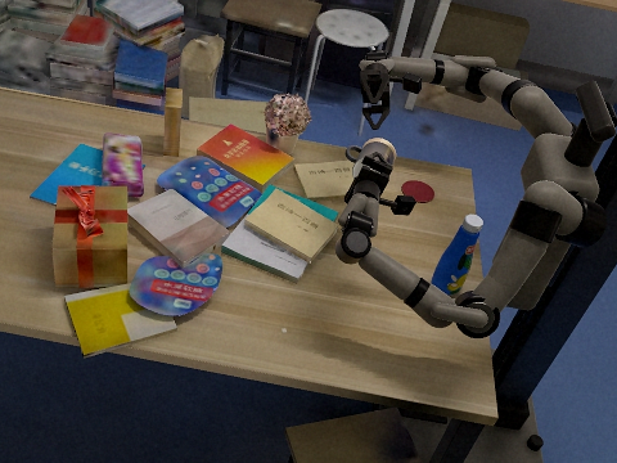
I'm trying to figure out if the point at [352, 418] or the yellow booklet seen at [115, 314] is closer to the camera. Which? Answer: The yellow booklet seen at [115, 314]
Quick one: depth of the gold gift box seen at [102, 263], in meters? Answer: 1.55 meters
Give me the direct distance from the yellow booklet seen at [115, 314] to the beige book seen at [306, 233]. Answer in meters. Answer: 0.50 meters
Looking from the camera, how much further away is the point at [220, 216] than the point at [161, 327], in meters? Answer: 0.26 meters
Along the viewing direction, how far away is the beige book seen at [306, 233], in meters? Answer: 1.78 meters
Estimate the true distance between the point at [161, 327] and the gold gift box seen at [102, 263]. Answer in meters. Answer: 0.19 meters
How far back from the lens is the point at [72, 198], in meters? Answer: 1.55 meters
